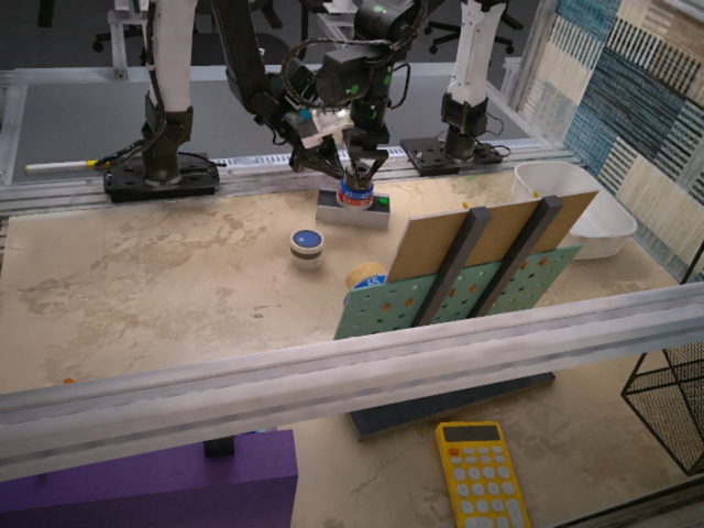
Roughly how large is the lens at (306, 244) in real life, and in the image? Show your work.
Physical size ≈ 6.8 cm
Edges: (304, 270), (308, 229)
Apparent size = √((308 − 304)² + (270 − 229)²) = 41 px
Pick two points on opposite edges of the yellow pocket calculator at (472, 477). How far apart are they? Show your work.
Physical size ≈ 8.4 cm
Edges: (447, 484), (512, 468)
Apparent size = √((512 − 447)² + (484 − 468)²) = 67 px
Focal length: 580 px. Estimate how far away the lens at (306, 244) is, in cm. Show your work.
Depth = focal length × physical size ÷ apparent size = 580 × 6.8 ÷ 41 = 96.2 cm
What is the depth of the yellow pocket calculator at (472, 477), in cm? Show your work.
Depth = focal length × physical size ÷ apparent size = 580 × 8.4 ÷ 67 = 72.7 cm
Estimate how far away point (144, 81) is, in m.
1.373
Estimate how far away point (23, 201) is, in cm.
98.8
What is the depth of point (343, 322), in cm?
66.5
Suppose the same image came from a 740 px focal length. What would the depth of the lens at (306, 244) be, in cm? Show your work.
Depth = focal length × physical size ÷ apparent size = 740 × 6.8 ÷ 41 = 122.7 cm
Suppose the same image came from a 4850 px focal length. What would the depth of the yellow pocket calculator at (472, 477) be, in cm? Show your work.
Depth = focal length × physical size ÷ apparent size = 4850 × 8.4 ÷ 67 = 608.1 cm
